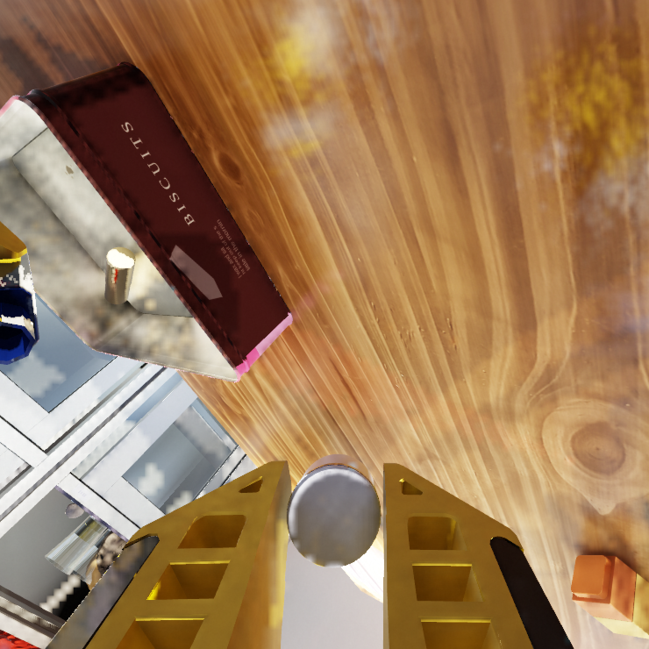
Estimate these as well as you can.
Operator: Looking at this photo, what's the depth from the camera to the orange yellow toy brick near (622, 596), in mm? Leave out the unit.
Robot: 266
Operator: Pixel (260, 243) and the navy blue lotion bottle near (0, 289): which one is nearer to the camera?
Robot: navy blue lotion bottle near (0, 289)
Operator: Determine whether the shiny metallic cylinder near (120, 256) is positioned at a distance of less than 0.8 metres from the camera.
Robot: yes
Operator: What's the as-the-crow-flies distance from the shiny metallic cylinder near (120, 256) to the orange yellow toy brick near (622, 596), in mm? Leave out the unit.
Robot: 449
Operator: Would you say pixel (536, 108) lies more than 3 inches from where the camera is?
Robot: yes
